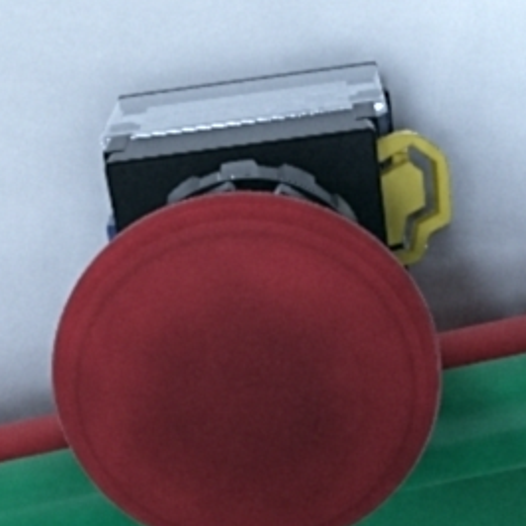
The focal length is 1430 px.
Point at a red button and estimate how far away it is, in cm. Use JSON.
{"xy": [210, 339], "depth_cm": 13.3}
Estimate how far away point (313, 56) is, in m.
0.20
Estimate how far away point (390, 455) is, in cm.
13.9
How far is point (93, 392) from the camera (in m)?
0.14
